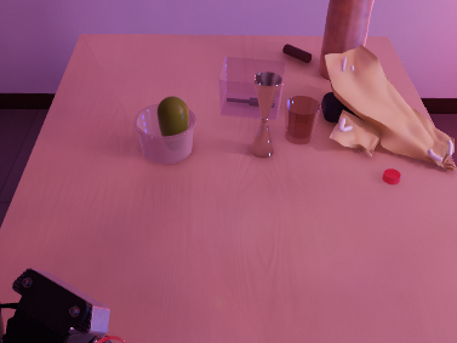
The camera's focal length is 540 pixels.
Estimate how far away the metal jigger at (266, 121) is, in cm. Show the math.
Physical span ~ 16.4 cm
Opposite edges: (265, 158), (268, 71)
Apparent span = sqrt((268 - 265)**2 + (158 - 71)**2) = 87 px
Depth = focal length * physical span / apparent span = 540 * 16.4 / 87 = 101.8 cm
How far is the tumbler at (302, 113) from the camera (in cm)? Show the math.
Physical span ~ 9.5 cm
Opposite edges: (301, 144), (303, 95)
Apparent span = sqrt((303 - 301)**2 + (144 - 95)**2) = 49 px
Depth = focal length * physical span / apparent span = 540 * 9.5 / 49 = 104.7 cm
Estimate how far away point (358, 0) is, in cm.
111.4
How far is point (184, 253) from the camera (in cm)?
84.5
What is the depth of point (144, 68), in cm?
127.4
